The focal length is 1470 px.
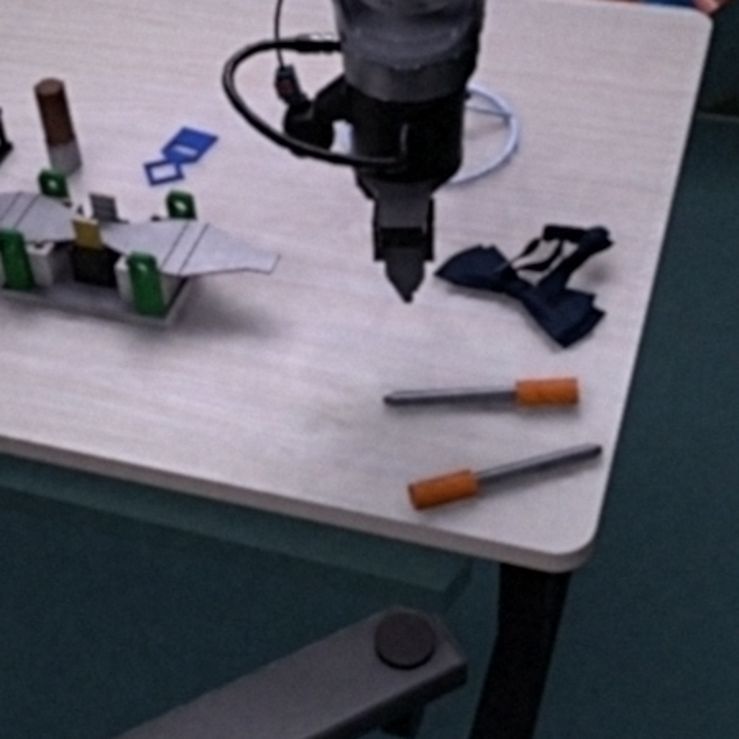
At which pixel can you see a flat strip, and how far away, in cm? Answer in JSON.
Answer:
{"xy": [196, 250], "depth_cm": 101.4}

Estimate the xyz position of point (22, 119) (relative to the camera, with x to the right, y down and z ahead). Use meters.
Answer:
(-0.290, -0.209, 1.209)

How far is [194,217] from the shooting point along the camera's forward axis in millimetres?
1044

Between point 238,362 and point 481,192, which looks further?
point 481,192

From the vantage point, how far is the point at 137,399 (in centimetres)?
97.9

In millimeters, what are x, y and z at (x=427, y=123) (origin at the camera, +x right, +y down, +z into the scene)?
(32, -137, 819)

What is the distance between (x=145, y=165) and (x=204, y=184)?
0.177ft

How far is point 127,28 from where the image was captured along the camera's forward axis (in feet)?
4.260

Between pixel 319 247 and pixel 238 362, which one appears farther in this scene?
pixel 319 247

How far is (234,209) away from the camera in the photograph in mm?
1115

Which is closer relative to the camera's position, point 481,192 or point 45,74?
point 481,192

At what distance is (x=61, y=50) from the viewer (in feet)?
4.196

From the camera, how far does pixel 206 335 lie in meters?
1.020

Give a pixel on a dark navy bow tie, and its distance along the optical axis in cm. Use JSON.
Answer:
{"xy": [567, 312], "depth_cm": 100.5}

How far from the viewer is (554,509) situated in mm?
904

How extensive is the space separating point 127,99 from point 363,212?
255 millimetres

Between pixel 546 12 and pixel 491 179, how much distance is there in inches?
9.37

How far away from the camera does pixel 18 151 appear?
1.177 metres

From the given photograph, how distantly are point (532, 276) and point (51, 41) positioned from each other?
51.7 centimetres

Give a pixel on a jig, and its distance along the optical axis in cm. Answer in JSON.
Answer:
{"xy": [63, 289], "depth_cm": 104.1}
